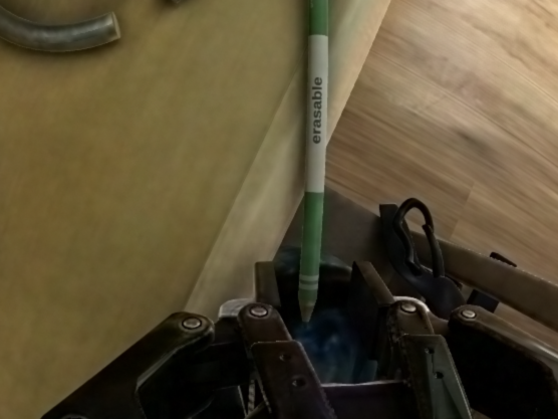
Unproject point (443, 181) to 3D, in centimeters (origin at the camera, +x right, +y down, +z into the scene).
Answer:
(37.8, -6.4, 98.6)

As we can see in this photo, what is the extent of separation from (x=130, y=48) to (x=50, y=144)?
51mm

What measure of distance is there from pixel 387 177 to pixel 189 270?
2.791 feet

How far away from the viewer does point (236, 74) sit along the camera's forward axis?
6.73 inches

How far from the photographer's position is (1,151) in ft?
0.540

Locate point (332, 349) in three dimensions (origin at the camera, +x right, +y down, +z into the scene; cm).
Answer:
(2.8, 7.0, 21.9)

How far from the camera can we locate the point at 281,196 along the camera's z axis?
0.586 ft

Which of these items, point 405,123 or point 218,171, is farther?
point 405,123

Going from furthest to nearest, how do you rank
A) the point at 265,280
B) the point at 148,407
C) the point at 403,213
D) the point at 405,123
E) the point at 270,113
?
1. the point at 405,123
2. the point at 403,213
3. the point at 270,113
4. the point at 265,280
5. the point at 148,407

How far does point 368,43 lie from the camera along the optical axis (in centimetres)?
18.2

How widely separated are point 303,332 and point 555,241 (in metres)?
1.066

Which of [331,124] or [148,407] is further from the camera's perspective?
[331,124]

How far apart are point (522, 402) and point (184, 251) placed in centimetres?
13.3

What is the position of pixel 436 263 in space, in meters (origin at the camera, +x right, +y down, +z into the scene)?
(0.152, 0.051, 0.413)

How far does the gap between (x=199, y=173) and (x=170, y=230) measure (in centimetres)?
2.5

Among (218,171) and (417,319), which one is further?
(218,171)

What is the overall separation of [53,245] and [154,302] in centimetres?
4.9

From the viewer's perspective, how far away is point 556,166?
1011 mm

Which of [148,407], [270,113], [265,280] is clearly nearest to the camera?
[148,407]

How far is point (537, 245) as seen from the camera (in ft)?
3.355

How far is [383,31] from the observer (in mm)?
948

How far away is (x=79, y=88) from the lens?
166 millimetres

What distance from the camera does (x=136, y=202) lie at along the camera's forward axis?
172 mm
